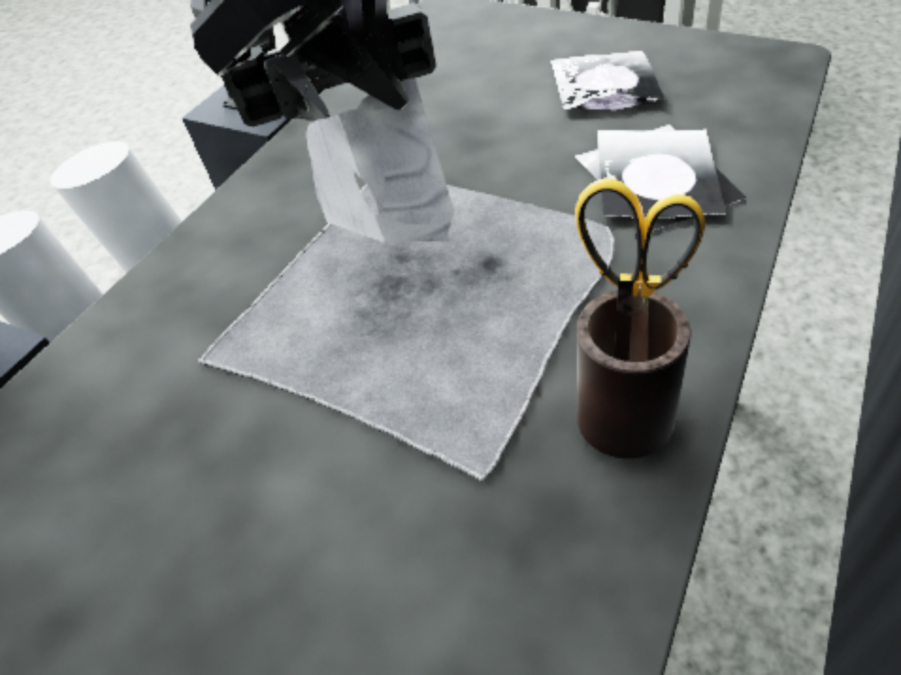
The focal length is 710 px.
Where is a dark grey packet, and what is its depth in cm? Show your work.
Location: (613, 91)
Opposite edges: (558, 86), (655, 77)
Apparent size = √((655 − 558)² + (86 − 77)²) = 97 px
Physical size ≈ 12.8 cm
Distance from the camera = focal length × physical size ÷ apparent size = 710 × 12.8 ÷ 97 = 93.7 cm
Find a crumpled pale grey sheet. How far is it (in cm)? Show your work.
Location: (402, 149)
Opposite edges: (357, 107), (396, 240)
Apparent size = √((396 − 357)² + (240 − 107)²) = 139 px
Physical size ≈ 10.4 cm
Distance from the camera = focal length × physical size ÷ apparent size = 710 × 10.4 ÷ 139 = 53.1 cm
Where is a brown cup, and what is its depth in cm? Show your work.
Location: (611, 417)
Opposite edges: (576, 373), (684, 373)
Apparent size = 684 − 576 = 108 px
Physical size ≈ 7.7 cm
Distance from the camera = focal length × physical size ÷ apparent size = 710 × 7.7 ÷ 108 = 50.6 cm
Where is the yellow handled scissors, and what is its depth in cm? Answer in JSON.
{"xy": [641, 293], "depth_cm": 51.6}
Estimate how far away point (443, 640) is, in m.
0.485
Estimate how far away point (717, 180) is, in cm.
78.4
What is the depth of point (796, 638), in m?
1.186
